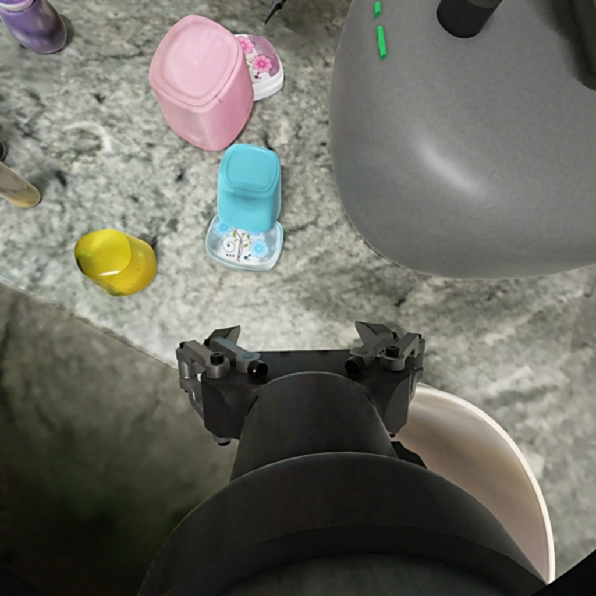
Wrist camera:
fingertips → the blue plastic container seen at (246, 173) ... 12 inches
gripper nearer point (354, 46) vs the yellow container seen at (121, 270) ... The yellow container seen at (121, 270)
end effector aim correction toward point (548, 252) ... Right 13 inches; up 2 inches
point (491, 31) horizontal offset from tool tip ... Right 9 inches
